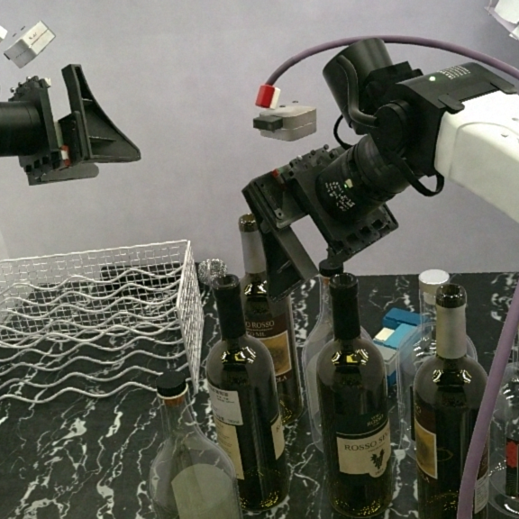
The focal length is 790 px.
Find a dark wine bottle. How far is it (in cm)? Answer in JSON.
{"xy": [248, 404], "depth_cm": 84.8}
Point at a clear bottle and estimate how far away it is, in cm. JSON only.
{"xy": [186, 471], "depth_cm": 76.0}
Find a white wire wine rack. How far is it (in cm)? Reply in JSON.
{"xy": [189, 263], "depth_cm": 122.1}
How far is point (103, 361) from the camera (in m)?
1.22
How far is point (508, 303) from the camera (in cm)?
124.3
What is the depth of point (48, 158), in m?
0.83
